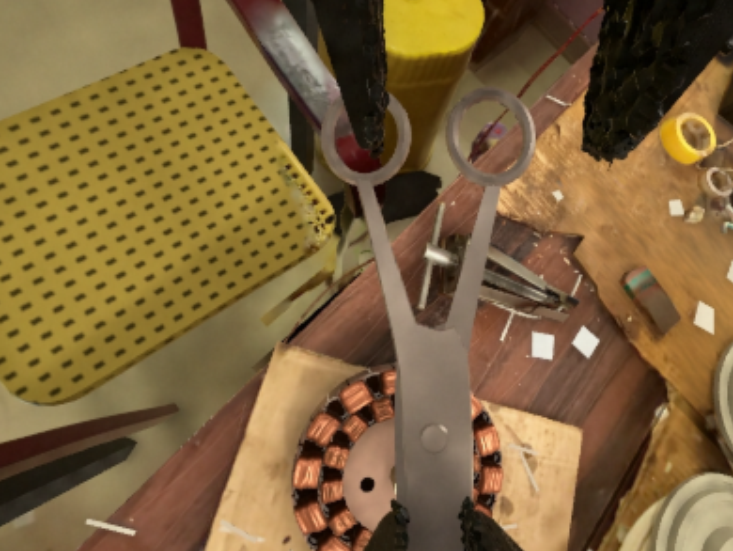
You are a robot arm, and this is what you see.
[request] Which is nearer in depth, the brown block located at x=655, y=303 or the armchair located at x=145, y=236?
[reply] the brown block
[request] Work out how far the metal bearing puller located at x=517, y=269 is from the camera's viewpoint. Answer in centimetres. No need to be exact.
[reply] 29 cm
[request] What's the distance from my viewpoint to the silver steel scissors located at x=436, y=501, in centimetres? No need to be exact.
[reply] 9 cm
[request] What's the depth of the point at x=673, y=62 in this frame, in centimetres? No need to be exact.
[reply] 5 cm
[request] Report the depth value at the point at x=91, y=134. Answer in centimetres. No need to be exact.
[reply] 57 cm
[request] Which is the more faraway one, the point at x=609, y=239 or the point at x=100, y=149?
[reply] the point at x=100, y=149
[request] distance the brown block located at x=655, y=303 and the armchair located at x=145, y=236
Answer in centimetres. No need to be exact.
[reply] 61 cm
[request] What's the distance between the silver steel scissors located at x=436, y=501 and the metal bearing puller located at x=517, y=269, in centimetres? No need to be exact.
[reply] 23 cm
